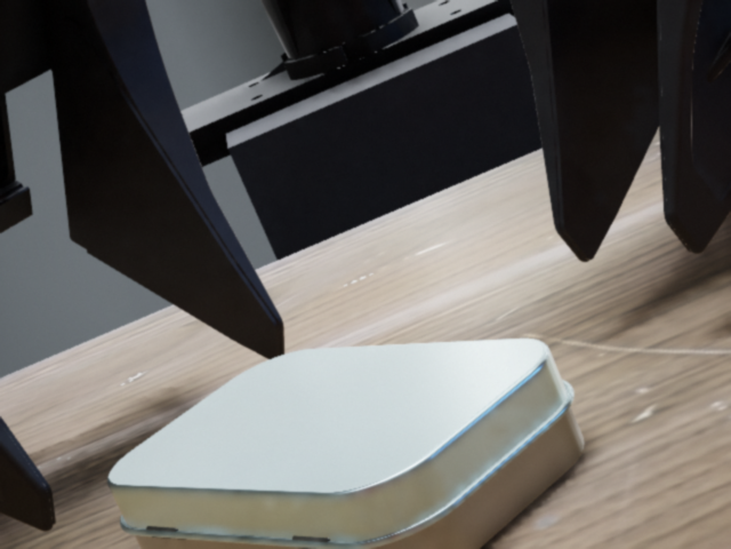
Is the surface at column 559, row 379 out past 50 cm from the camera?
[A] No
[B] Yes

[A] No

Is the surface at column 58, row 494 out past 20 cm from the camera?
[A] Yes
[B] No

[A] Yes

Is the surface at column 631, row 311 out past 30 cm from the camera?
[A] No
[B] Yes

[B] Yes

